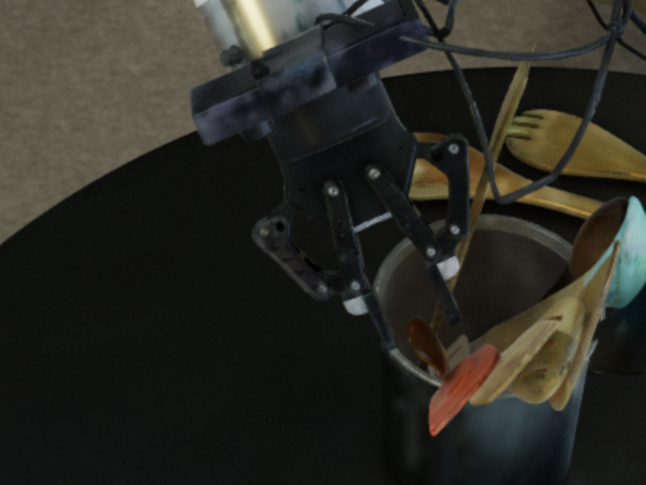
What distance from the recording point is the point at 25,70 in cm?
264.3

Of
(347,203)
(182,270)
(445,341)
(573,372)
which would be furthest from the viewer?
(182,270)

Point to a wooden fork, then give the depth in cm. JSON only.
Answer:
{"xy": [619, 162], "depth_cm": 148.4}

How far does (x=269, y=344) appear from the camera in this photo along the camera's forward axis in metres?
1.391

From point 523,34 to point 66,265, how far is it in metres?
1.354

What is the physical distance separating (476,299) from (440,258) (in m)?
0.193

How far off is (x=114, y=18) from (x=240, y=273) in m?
1.337

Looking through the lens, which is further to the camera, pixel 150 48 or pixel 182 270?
pixel 150 48

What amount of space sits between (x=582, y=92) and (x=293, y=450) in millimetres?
409

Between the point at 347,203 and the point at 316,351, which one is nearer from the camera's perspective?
the point at 347,203

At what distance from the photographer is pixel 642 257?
1.098m

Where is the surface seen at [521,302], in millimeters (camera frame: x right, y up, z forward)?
(134, -40, 1307)

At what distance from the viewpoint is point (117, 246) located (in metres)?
1.452

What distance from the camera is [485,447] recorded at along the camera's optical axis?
1.218 m

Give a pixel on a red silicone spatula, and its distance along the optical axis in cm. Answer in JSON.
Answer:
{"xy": [469, 373], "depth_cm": 111.2}

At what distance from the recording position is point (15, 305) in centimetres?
141.7

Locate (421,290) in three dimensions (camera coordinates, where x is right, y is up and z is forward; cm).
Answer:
(6.5, -3.2, 128.9)

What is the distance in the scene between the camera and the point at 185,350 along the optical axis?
1.389m

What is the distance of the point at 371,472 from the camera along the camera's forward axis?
4.329 ft

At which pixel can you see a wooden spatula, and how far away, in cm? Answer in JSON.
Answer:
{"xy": [499, 380], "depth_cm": 102.9}
